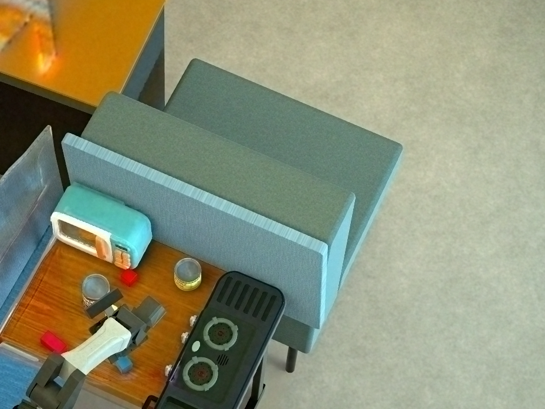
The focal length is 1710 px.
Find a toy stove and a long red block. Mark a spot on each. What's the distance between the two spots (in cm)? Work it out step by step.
Toy stove: at (223, 341), depth ≈ 411.0 cm
Long red block: at (47, 338), depth ≈ 409.6 cm
Offset across the image ≈ 42.0 cm
Depth offset = 411.0 - 409.6 = 1.4 cm
Total distance = √(offset across the image² + depth offset²) = √(42.0² + 1.4²) = 42.0 cm
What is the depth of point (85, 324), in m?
4.15
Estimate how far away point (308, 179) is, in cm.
403.7
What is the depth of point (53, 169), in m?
4.42
